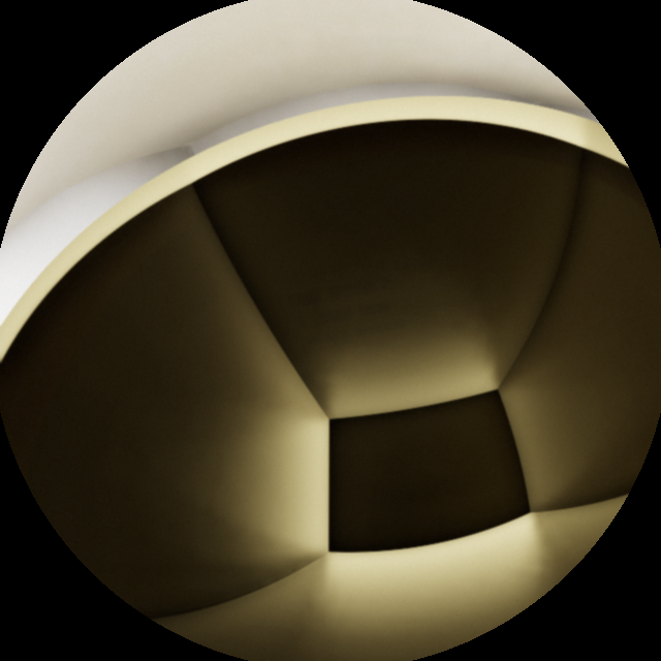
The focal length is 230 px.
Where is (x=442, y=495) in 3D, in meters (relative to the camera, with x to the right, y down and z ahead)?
(0.064, 0.094, 0.100)

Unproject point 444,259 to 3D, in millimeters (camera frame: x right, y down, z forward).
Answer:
(35, -22, 65)

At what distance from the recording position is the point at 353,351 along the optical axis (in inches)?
3.84

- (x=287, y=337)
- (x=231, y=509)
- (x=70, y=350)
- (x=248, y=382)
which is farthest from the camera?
(x=287, y=337)

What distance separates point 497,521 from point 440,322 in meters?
0.123

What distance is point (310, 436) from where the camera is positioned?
0.359 ft

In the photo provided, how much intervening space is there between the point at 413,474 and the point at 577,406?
9.6 cm

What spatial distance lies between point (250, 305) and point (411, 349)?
6.8cm

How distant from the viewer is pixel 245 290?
7.2cm

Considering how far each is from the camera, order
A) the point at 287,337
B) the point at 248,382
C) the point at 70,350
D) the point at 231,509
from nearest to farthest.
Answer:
the point at 70,350
the point at 231,509
the point at 248,382
the point at 287,337

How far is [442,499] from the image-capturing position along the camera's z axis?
0.098m

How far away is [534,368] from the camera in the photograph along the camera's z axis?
0.289 feet

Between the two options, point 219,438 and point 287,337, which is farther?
point 287,337

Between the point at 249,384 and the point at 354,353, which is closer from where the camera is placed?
the point at 249,384

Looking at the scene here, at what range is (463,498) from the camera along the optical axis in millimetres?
95

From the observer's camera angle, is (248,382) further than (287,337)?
No

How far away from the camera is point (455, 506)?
93 mm

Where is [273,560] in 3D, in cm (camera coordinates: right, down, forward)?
(-1.8, 7.3, 4.7)

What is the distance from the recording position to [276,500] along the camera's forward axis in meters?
0.062

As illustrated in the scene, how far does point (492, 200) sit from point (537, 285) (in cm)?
4.7

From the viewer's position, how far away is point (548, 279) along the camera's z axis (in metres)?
0.065

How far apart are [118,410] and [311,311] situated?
0.215ft

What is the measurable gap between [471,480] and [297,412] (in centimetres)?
11.0
